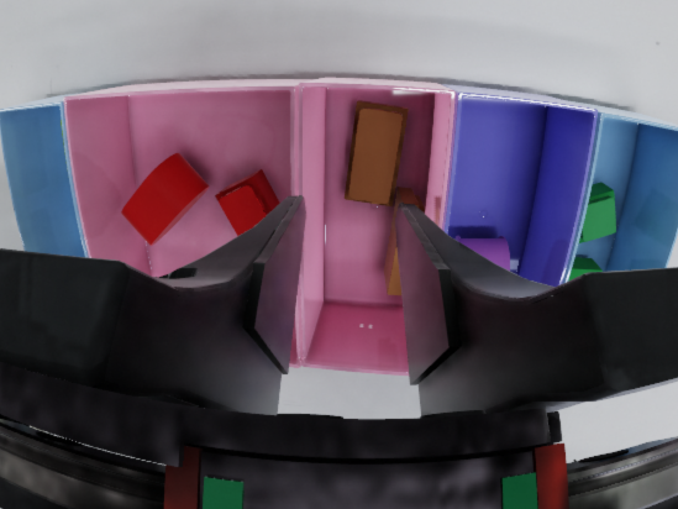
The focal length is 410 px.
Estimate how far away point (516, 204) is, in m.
0.262
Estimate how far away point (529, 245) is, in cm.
26.2
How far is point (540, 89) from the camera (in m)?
0.239
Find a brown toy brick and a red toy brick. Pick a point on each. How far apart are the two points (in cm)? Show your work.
Brown toy brick: at (364, 163), depth: about 25.1 cm
Red toy brick: at (171, 184), depth: about 24.3 cm
Gap in the image plane: about 12.4 cm
Depth gap = 25.1 - 24.3 = 0.8 cm
Straight-line distance = sqrt(gap in the image plane^2 + depth gap^2) = sqrt(12.4^2 + 0.8^2) = 12.4 cm
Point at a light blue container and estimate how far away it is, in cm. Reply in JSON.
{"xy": [24, 142], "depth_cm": 23.6}
